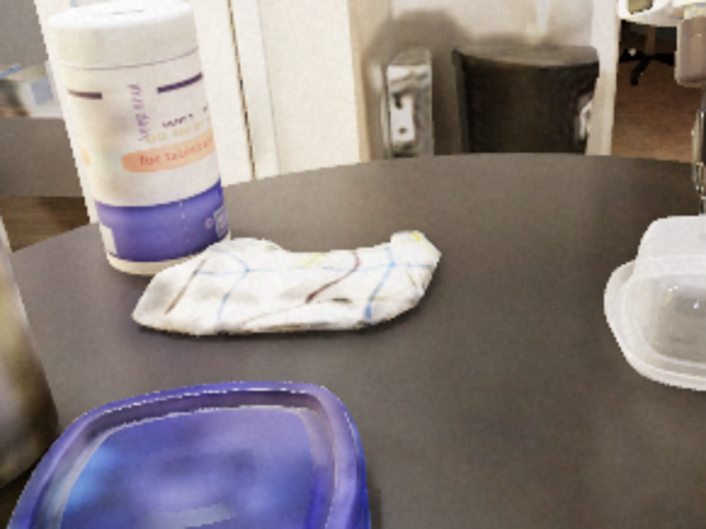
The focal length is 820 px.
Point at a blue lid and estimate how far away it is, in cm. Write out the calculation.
Location: (163, 505)
Edges: (7, 528), (365, 488)
Apparent size = √((365 − 7)² + (528 − 488)²) = 360 px
True size ≈ 17.3 cm
Distance = focal length × true size ÷ apparent size = 820 × 17.3 ÷ 360 = 39.4 cm
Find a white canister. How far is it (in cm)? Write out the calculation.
Location: (154, 185)
Edges: (85, 171), (215, 148)
Apparent size = √((215 − 85)² + (171 − 148)²) = 132 px
True size ≈ 10.6 cm
Distance = focal length × true size ÷ apparent size = 820 × 10.6 ÷ 132 = 65.8 cm
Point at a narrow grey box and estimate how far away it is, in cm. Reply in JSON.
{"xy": [413, 117], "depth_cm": 232.4}
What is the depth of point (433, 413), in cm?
51.0
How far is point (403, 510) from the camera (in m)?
0.44
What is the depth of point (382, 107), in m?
2.39
